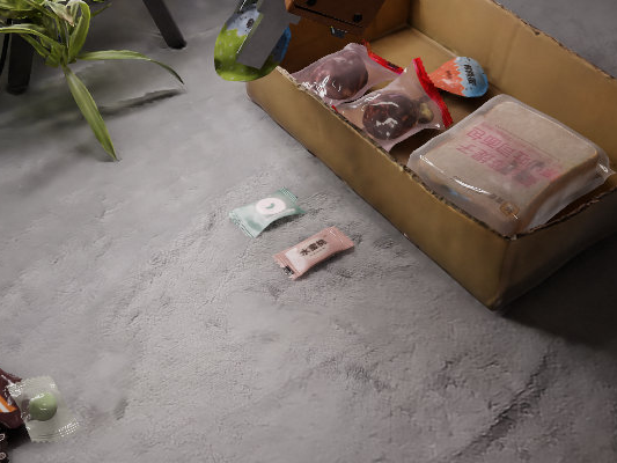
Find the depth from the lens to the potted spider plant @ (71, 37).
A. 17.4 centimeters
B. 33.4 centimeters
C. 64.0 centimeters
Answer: C. 64.0 centimeters
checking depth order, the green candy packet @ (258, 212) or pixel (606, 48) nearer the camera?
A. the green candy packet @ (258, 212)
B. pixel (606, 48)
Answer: A. the green candy packet @ (258, 212)
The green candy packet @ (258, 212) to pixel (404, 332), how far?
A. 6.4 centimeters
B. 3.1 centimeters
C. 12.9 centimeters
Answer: C. 12.9 centimeters
